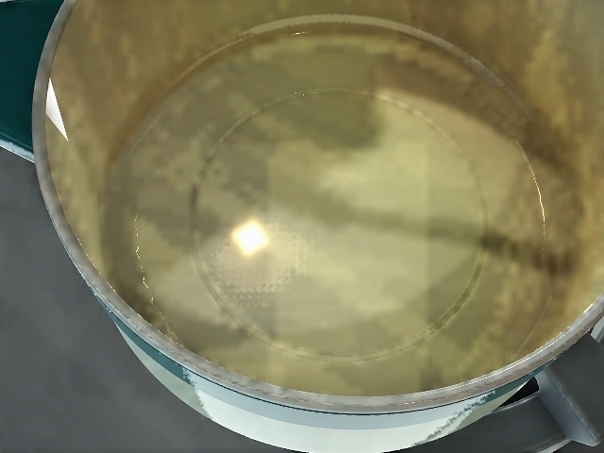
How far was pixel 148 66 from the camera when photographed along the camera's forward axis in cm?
25.5

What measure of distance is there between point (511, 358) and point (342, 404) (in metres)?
0.075

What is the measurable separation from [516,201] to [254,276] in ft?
0.224

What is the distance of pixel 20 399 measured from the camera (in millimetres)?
263

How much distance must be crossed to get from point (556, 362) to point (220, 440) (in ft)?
0.279

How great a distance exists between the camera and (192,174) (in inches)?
10.19

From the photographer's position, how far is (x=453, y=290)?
247 millimetres

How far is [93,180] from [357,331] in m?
0.071

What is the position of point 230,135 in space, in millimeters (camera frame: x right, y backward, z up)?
(-18, -263, 23)

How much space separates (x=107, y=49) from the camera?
23.2cm

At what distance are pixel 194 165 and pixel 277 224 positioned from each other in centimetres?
2.6

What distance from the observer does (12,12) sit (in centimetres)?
21.5

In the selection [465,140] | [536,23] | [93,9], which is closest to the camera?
[93,9]

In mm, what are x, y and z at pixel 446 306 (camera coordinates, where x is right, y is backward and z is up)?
(34, -245, -19)

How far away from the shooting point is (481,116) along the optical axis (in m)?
0.268

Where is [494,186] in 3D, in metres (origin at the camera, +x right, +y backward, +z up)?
(0.048, -0.259, 0.010)

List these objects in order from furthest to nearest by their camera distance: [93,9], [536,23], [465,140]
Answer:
[465,140] > [536,23] > [93,9]

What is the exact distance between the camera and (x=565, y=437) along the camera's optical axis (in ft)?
0.824

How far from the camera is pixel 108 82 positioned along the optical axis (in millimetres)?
239

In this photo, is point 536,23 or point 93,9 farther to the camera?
point 536,23

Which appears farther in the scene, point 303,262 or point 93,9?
point 303,262

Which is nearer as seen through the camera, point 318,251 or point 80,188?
point 80,188

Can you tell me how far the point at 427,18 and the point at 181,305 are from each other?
0.098m
